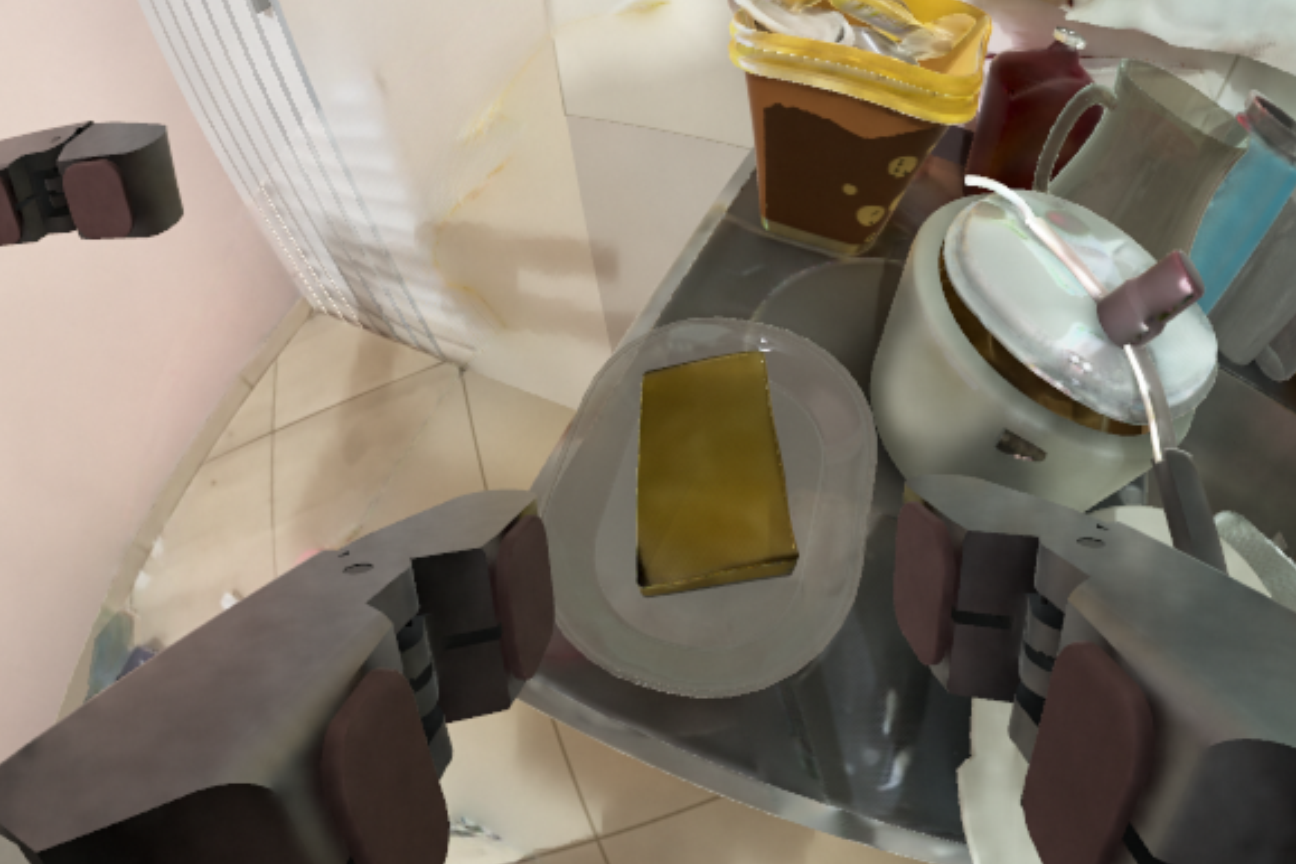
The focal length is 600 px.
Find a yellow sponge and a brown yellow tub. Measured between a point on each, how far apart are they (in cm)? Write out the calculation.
Yellow sponge: at (719, 482), depth: about 29.2 cm
Brown yellow tub: at (838, 157), depth: about 34.0 cm
Gap in the image plane: about 21.2 cm
Depth gap = 34.0 - 29.2 = 4.8 cm
Distance = sqrt(gap in the image plane^2 + depth gap^2) = sqrt(21.2^2 + 4.8^2) = 21.7 cm
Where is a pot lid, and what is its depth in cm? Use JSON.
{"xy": [1062, 269], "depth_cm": 23.4}
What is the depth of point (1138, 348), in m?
0.205
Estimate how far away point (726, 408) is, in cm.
30.7
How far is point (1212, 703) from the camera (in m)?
0.036
